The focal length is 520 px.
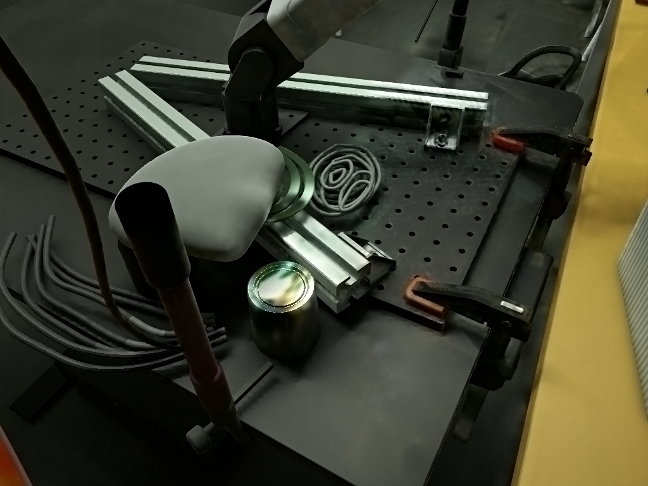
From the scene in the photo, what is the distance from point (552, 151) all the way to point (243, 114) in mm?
350

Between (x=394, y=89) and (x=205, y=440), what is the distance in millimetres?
452

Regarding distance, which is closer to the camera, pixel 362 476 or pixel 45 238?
pixel 362 476

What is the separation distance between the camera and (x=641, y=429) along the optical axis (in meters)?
0.400

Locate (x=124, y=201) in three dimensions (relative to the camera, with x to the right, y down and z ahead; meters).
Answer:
(-0.086, -0.018, 0.223)

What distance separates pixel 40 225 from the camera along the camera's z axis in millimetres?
528

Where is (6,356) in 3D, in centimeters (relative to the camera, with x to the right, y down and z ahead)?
(-80.3, 28.7, 131.0)

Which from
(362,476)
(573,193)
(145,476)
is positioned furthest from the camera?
(573,193)

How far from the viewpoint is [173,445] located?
3.586 ft

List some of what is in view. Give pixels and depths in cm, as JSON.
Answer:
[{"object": "metal container", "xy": [292, 296], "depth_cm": 40.2}]

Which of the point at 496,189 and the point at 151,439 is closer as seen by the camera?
the point at 496,189

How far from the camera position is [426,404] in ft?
1.319

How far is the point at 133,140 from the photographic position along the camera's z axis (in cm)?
63.6

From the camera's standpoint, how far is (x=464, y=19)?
0.735 meters

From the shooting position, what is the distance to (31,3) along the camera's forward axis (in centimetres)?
97.9

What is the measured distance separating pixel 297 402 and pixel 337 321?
83mm

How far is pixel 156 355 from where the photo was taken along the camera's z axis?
41.6 cm

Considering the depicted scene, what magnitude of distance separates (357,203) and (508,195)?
0.178 meters
